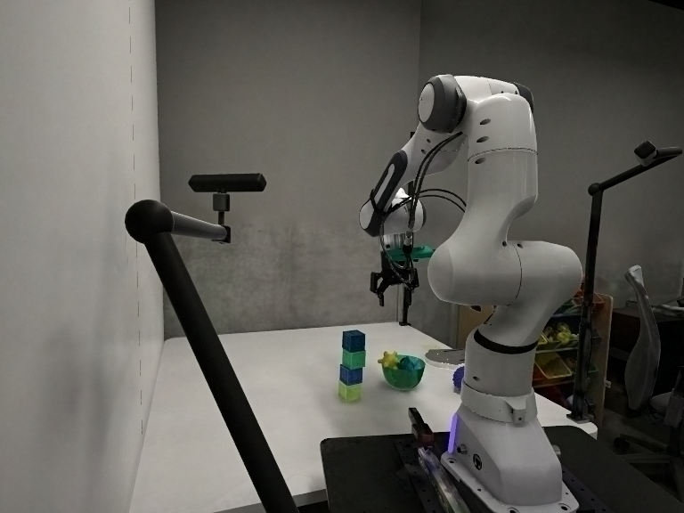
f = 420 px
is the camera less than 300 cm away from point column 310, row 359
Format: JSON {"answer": true}
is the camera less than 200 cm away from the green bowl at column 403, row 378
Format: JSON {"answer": true}
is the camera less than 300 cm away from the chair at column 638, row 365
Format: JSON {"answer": true}
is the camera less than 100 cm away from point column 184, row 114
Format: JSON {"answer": false}
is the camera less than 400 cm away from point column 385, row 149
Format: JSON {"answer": true}
